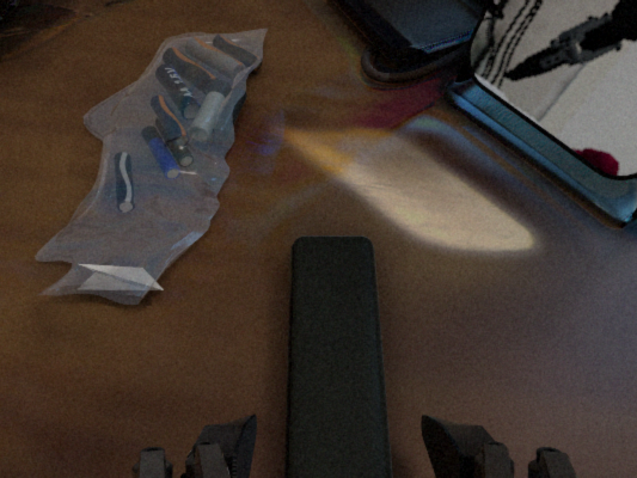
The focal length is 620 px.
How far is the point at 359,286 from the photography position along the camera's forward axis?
0.308m

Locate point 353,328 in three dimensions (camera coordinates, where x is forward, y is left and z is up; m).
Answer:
(0.293, -0.016, -0.042)

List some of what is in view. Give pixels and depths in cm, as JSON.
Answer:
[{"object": "black remote control", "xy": [345, 293], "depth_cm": 30.6}, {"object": "black wire basket", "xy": [10, 10], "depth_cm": 49.5}, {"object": "looped cable", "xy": [367, 69], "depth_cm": 44.2}]

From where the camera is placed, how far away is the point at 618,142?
33.6 cm

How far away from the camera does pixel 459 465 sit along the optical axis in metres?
0.167

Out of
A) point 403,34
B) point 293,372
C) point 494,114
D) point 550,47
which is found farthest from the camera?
point 403,34

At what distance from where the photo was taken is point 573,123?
35.4 cm

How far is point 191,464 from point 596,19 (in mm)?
306

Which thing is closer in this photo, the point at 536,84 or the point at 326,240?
the point at 326,240

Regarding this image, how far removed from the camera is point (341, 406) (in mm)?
268

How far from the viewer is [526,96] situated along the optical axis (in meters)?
0.373

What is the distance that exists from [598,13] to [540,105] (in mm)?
57

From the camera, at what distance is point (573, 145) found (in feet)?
1.169

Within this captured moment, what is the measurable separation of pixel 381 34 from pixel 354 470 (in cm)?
33.0

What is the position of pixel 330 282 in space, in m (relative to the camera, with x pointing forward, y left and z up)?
(0.309, -0.006, -0.022)

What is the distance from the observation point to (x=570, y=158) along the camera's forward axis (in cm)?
37.7

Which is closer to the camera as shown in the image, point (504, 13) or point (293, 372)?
point (293, 372)

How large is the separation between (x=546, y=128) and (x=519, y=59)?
45 mm
